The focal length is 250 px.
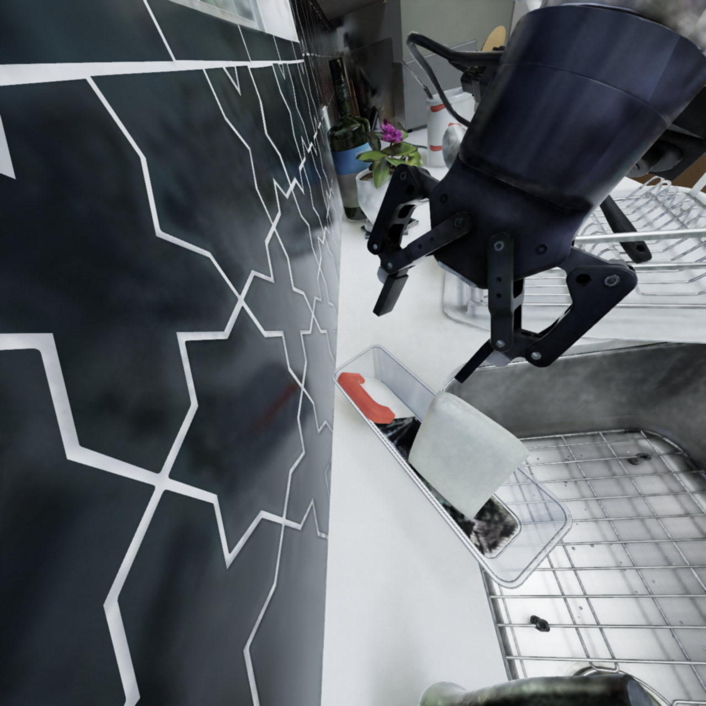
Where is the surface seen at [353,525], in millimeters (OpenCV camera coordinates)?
(1, 171, 251)

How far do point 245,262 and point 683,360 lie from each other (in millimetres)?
546

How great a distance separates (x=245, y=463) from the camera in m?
0.14

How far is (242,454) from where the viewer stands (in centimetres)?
13.9

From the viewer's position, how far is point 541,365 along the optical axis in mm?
145

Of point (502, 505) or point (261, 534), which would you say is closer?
point (261, 534)

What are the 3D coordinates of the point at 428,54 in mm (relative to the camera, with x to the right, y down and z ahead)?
(309, -1223, 1040)

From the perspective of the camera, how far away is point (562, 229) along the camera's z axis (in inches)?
4.74

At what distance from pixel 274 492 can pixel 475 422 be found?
0.496 ft

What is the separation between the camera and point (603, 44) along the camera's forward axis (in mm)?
81

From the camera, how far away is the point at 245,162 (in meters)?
0.19

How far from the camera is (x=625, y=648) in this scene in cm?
31.5

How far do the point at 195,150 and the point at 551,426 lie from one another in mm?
610

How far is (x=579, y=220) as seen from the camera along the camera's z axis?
0.383 ft

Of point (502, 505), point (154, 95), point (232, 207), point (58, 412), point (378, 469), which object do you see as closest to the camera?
point (58, 412)

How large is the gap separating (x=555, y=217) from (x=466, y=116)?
909 mm

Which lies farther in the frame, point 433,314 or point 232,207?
point 433,314
